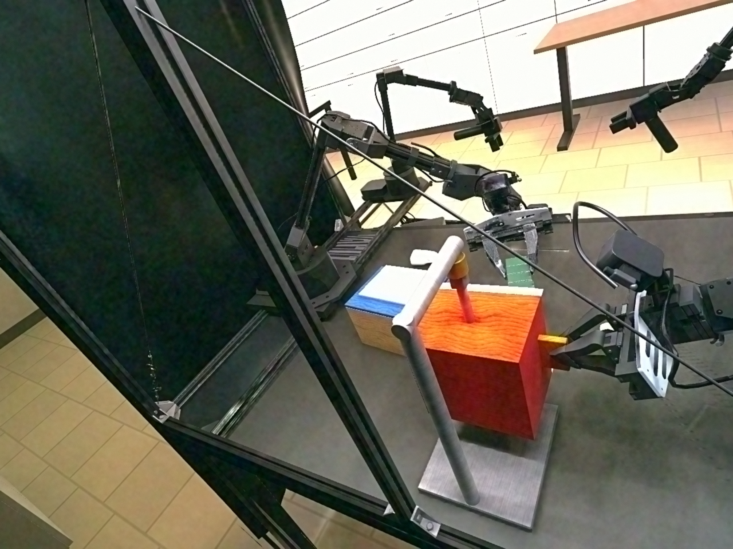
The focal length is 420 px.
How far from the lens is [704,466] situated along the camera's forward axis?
0.491m

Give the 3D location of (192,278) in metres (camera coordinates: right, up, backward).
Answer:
(-0.392, -0.008, -0.952)

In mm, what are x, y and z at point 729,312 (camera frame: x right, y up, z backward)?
(313, -33, -365)

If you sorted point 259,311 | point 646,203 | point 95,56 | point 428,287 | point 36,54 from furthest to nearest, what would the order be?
point 646,203, point 259,311, point 36,54, point 428,287, point 95,56

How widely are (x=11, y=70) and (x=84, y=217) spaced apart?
0.803 feet

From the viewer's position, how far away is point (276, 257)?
32.9cm

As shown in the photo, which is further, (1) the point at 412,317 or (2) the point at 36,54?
(2) the point at 36,54

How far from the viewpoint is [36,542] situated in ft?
5.019

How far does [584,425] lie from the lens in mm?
579

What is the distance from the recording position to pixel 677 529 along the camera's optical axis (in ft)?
1.485

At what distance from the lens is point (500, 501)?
525 mm

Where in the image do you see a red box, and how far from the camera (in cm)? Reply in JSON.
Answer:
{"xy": [487, 404], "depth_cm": 51.9}

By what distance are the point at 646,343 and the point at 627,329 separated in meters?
0.025

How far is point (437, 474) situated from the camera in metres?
0.581

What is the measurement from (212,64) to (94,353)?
0.674m

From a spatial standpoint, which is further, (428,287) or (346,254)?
(346,254)

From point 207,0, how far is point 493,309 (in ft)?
3.083

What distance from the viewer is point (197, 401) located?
911 mm
